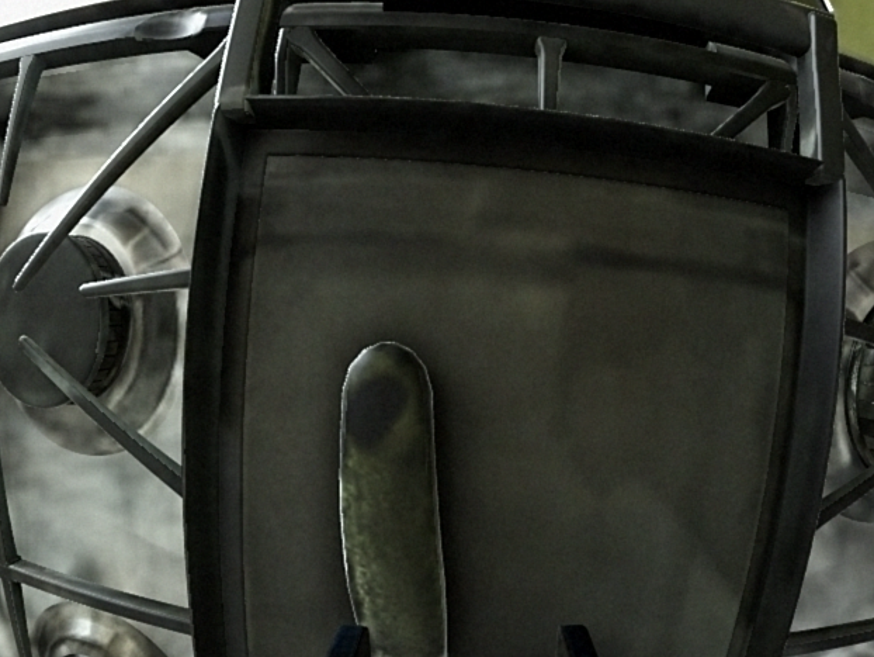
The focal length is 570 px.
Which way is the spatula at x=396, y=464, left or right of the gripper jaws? Left.
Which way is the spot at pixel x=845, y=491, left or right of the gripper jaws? Right.
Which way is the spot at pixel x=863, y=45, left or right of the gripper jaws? Right.
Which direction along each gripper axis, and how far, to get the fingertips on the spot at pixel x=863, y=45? Right: 19.4 centimetres, up: 21.7 centimetres and forward: 8.5 centimetres.
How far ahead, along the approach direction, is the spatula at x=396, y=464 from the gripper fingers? 3.7 centimetres.
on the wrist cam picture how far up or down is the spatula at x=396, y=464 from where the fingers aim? Up: 4.0 centimetres.
